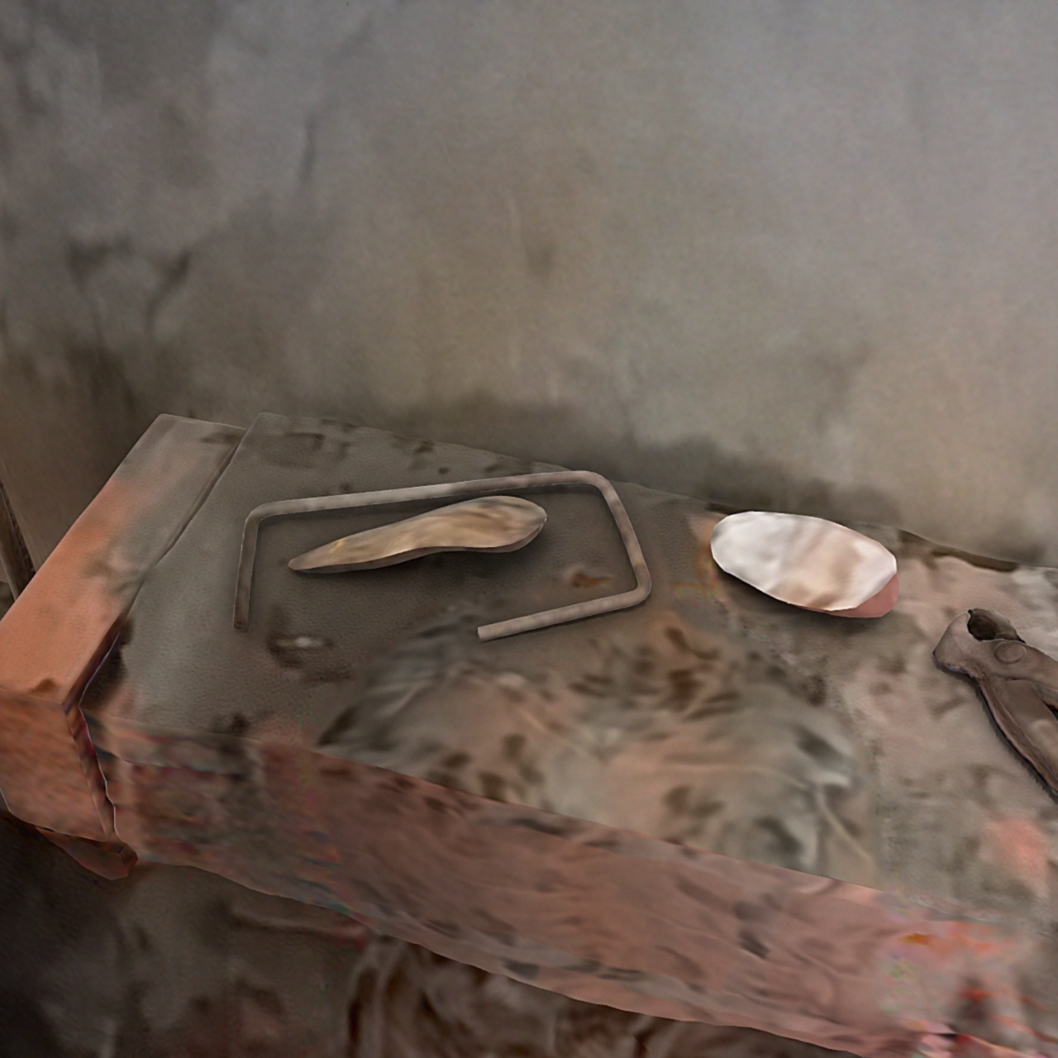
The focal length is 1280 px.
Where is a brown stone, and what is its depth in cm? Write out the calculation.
Location: (452, 531)
Edges: (323, 545), (546, 518)
Span in pixels = √((546 - 323)² + (545 - 518)²) = 225 px
True span ≈ 8.9 cm
Depth = focal length × true span / span in pixels = 1280 × 8.9 / 225 = 50.6 cm
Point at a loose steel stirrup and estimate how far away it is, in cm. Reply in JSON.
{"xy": [239, 618], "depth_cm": 46.4}
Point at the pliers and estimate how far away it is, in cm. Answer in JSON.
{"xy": [976, 647], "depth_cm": 45.2}
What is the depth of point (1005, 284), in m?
0.43
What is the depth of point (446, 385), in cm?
52.5
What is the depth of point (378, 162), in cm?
46.1
